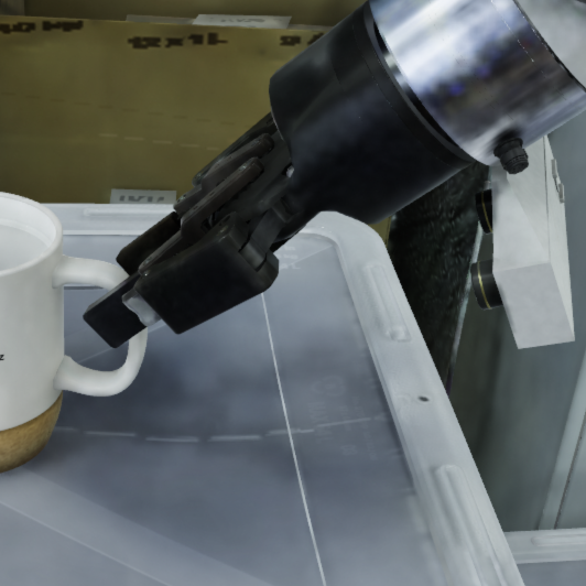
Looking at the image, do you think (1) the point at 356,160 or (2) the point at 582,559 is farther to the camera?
(2) the point at 582,559

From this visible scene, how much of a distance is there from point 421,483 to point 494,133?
0.667 feet

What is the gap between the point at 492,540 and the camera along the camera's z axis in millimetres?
527

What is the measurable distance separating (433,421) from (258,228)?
0.199 meters

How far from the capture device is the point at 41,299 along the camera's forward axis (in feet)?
1.707

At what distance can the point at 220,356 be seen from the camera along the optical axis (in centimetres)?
66.5

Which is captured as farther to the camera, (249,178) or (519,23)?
(249,178)

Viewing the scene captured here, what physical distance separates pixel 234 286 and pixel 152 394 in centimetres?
20.2

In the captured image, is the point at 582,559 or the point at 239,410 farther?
the point at 582,559

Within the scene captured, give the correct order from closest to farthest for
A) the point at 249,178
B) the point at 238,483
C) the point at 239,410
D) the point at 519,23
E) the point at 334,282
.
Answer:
1. the point at 519,23
2. the point at 249,178
3. the point at 238,483
4. the point at 239,410
5. the point at 334,282

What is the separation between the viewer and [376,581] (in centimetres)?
51.2

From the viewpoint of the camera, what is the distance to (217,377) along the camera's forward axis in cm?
64.9

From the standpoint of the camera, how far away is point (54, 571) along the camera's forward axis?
50.2 cm

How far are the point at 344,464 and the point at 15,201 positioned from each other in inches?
8.16

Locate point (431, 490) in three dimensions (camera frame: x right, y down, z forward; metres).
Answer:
(0.066, 0.094, 0.554)

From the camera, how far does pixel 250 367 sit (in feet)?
2.157

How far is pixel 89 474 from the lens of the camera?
1.853 ft

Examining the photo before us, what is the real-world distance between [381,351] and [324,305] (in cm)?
6.7

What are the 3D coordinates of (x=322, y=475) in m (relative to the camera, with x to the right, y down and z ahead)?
(0.014, 0.090, 0.577)

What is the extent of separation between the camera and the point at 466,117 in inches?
16.56

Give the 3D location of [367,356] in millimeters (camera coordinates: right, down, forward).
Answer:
(42, 36, 664)

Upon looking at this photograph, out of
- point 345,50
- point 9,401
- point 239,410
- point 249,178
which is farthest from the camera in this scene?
point 239,410

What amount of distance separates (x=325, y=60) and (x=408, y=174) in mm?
53
